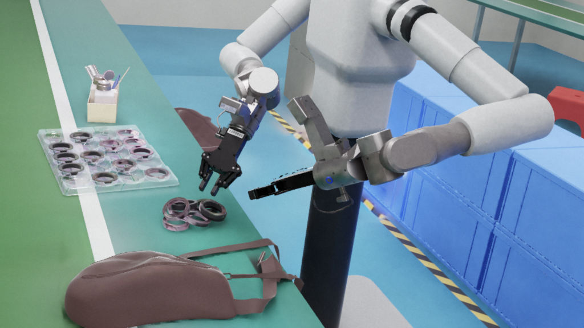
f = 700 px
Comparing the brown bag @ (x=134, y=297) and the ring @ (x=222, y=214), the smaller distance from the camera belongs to the brown bag.
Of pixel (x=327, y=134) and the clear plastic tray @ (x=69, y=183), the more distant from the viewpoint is the clear plastic tray @ (x=69, y=183).
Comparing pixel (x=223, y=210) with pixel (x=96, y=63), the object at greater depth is pixel (x=96, y=63).
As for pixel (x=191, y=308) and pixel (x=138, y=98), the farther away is pixel (x=138, y=98).
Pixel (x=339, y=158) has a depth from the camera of 3.9 feet.
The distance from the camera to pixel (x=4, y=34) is 8.8 feet.
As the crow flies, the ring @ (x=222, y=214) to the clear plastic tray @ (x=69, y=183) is 1.2 feet.
